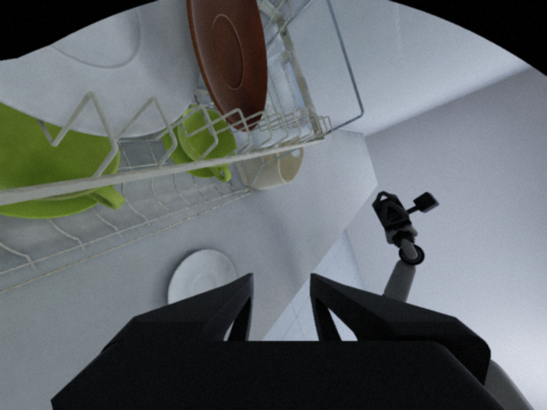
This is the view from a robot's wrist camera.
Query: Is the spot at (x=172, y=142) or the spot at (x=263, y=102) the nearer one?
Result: the spot at (x=263, y=102)
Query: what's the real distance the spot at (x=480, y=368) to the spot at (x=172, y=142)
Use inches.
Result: 15.1 inches
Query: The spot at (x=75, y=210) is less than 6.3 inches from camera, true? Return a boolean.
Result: false
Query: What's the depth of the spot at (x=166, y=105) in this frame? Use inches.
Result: 6.3 inches
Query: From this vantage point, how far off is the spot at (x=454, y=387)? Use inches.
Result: 1.2 inches
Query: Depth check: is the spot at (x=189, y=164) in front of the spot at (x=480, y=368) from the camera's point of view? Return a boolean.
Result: false
